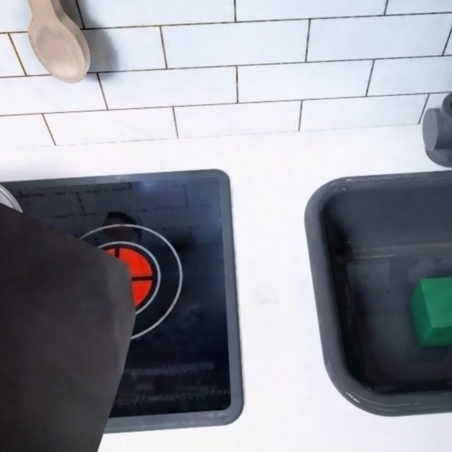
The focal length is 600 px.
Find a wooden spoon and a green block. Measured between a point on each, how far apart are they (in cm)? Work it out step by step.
Wooden spoon: pixel (52, 45), depth ≈ 37.2 cm
Green block: pixel (444, 302), depth ≈ 42.6 cm
Difference in the image plane ≈ 31.1 cm
Depth difference = 42.6 - 37.2 = 5.4 cm
Total distance = √(difference in the image plane² + depth difference²) = √(31.1² + 5.4²) = 31.6 cm
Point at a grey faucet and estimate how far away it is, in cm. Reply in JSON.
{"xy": [446, 128], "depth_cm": 43.2}
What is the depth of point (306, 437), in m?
0.355
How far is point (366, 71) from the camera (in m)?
0.433
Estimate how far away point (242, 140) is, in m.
0.479
